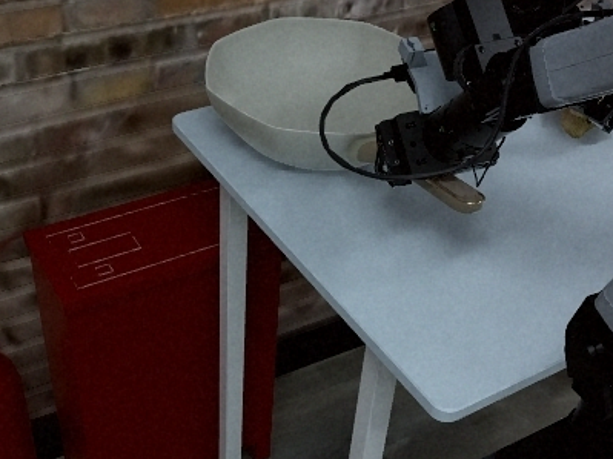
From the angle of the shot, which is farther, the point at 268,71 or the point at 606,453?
the point at 268,71

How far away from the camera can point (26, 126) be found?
4.199 feet

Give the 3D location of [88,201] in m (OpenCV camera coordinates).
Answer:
(-0.338, -0.043, 1.403)

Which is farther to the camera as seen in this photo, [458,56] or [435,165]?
[435,165]

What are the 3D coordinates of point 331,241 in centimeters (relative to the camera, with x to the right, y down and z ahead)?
(2.8, 1.4, 103.0)

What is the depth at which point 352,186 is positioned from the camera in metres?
1.119

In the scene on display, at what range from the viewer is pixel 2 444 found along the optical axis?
139.1 centimetres

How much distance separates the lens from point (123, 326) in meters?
1.305

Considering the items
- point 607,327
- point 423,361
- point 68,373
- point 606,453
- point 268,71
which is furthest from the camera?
point 68,373

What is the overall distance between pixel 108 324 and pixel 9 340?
284 millimetres

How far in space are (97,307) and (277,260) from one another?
0.291m

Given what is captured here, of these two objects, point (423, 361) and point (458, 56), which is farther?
point (423, 361)

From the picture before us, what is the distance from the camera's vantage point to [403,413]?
181.3 centimetres

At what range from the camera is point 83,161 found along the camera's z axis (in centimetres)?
135.8

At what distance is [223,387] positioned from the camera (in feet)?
4.669

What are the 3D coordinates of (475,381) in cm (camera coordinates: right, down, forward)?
(16.3, 14.7, 87.5)

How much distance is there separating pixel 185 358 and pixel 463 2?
0.802 meters

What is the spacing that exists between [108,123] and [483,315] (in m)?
0.666

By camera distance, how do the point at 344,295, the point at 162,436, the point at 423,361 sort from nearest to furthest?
1. the point at 423,361
2. the point at 344,295
3. the point at 162,436

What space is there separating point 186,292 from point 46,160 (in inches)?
11.08

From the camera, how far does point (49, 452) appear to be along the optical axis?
5.420 feet

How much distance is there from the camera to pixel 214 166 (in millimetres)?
1136

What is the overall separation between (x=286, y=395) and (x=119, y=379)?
53.8 centimetres
